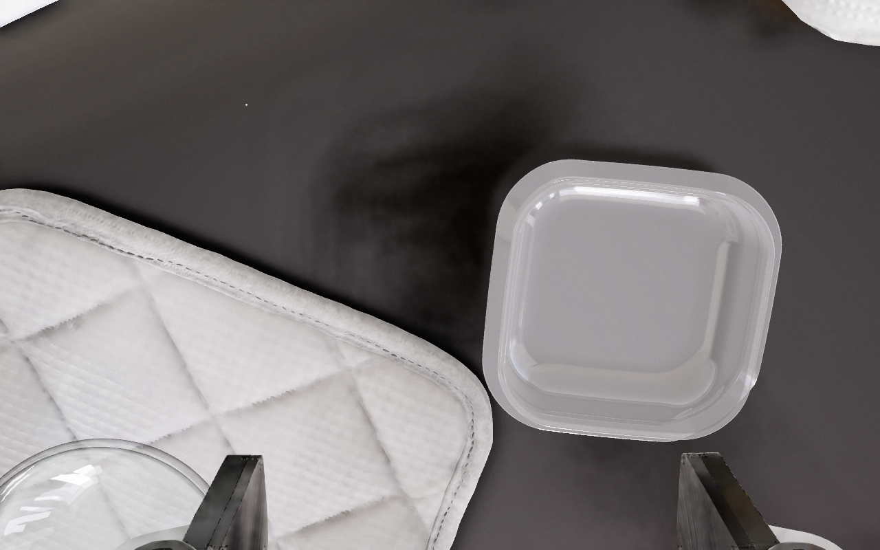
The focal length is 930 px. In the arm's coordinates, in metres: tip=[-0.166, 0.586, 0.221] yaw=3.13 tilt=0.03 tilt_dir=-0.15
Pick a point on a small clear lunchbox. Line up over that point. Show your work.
Small clear lunchbox: pixel (665, 356)
Going straight down, the gripper lands at: (468, 299)
Error right in the picture: about 0.071 m
Error up in the picture: about -0.021 m
Picture right, in the arm's axes = (cos(yaw), sin(yaw)) = (cos(3.13), sin(3.13)) = (-1.000, 0.012)
Picture up, in the arm's axes = (-sin(yaw), cos(yaw)) = (-0.012, -1.000)
Move = error right * picture right + error up * picture up = 0.071 * (-1.000, 0.012) + (-0.021) * (-0.012, -1.000) = (-0.071, 0.022) m
Goal = tip + move = (-0.166, 0.586) + (-0.071, 0.022) = (-0.237, 0.608) m
Length of the move = sqrt((-0.071)^2 + 0.022^2) = 0.074 m
Lined up before moving (within 0.02 m)? 0.074 >= 0.02, so no
